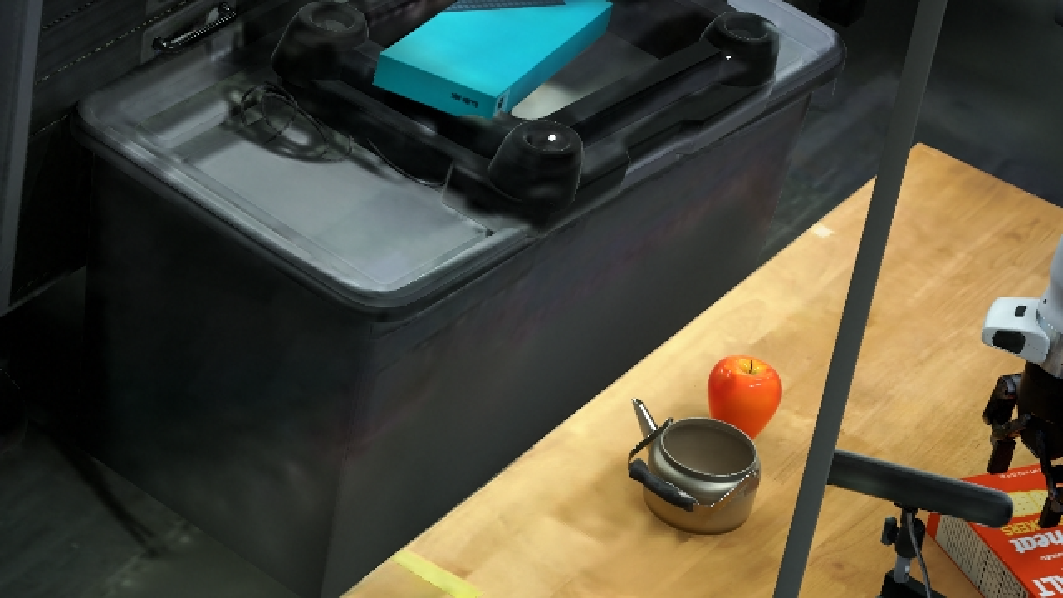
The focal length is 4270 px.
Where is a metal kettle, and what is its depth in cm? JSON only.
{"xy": [698, 464], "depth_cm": 432.3}
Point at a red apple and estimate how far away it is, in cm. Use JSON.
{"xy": [754, 384], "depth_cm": 433.2}
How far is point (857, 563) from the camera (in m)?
4.25
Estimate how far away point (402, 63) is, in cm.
520.5
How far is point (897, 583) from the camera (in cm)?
367.1
